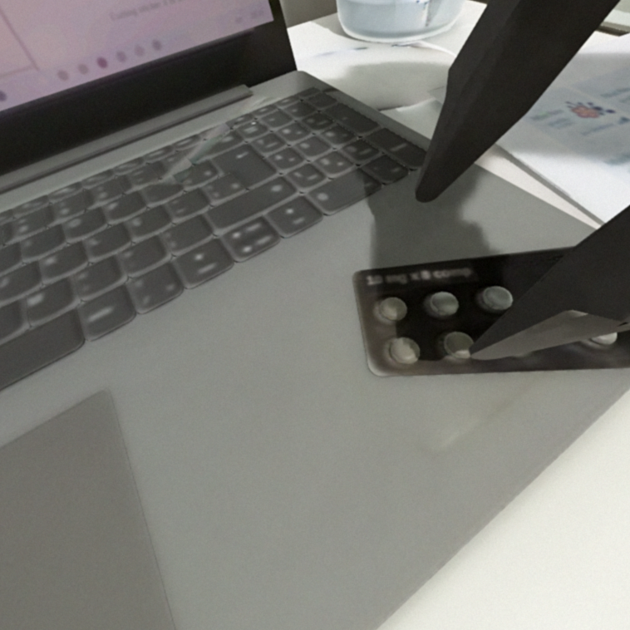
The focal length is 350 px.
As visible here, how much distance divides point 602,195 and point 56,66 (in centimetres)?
28.1

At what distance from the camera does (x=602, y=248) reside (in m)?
0.05

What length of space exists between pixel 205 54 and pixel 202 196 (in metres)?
0.12

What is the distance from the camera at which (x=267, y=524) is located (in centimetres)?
8.9

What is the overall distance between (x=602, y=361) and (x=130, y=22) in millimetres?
267

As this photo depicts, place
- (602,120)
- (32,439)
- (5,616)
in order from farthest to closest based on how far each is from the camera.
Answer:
(602,120)
(32,439)
(5,616)

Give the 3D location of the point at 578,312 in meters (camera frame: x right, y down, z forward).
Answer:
(0.041, -0.001, 0.056)

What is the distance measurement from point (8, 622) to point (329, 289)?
0.375ft

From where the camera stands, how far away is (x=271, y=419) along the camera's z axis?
10.2 centimetres

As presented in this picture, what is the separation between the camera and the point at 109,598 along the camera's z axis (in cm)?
8.4

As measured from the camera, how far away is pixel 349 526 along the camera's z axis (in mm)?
88

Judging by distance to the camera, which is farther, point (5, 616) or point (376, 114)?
point (376, 114)

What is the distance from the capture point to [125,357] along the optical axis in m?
0.12

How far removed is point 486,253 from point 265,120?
0.14 metres

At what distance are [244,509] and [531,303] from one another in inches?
3.14

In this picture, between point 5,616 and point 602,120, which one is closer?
point 5,616

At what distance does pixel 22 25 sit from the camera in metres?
0.16

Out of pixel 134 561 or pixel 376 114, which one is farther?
pixel 376 114

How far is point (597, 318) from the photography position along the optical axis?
59mm

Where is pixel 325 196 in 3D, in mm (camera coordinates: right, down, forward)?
(4, -53, 150)

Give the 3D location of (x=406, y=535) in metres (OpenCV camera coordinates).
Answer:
(0.021, 0.049, 0.086)

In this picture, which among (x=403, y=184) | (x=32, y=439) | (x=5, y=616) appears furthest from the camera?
(x=403, y=184)

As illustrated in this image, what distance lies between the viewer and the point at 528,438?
9.5 cm
